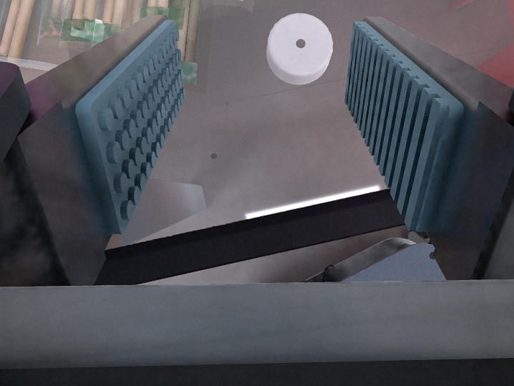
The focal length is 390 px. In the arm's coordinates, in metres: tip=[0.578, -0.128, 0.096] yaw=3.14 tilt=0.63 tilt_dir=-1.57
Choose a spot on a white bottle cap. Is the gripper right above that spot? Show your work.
White bottle cap: pixel (297, 26)
Spot straight below the gripper: (264, 123)
Gap right in the image ≈ 0.015 m
Gap up in the image ≈ 0.041 m
Image right, in the arm's axes = (cos(yaw), sin(yaw)) = (cos(3.14), sin(3.14)) = (-1.000, 0.002)
Image up, in the arm's axes = (-sin(yaw), cos(yaw)) = (-0.002, -1.000)
Move = gap right × image right + gap up × image up = 0.015 × (-1.000, 0.002) + 0.041 × (-0.002, -1.000) = (-0.015, -0.041) m
New position = tip + move = (0.578, -0.128) + (-0.015, -0.041) = (0.563, -0.169) m
Distance to move = √((-0.015)² + (-0.041)²) = 0.044 m
Lined up (within 0.02 m)? 0.044 ≥ 0.02, so no
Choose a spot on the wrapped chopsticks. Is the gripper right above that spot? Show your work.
Wrapped chopsticks: pixel (190, 19)
Spot straight below the gripper: (264, 123)
Gap right in the image ≈ -0.033 m
Gap up in the image ≈ 0.045 m
Image right, in the arm's axes = (cos(yaw), sin(yaw)) = (cos(3.14), sin(3.14)) = (-1.000, 0.002)
Image up, in the arm's axes = (-sin(yaw), cos(yaw)) = (-0.002, -1.000)
Move = gap right × image right + gap up × image up = -0.033 × (-1.000, 0.002) + 0.045 × (-0.002, -1.000) = (0.033, -0.045) m
New position = tip + move = (0.578, -0.128) + (0.033, -0.045) = (0.611, -0.173) m
Distance to move = √(0.033² + (-0.045)²) = 0.056 m
Lined up (within 0.02 m)? 0.056 ≥ 0.02, so no
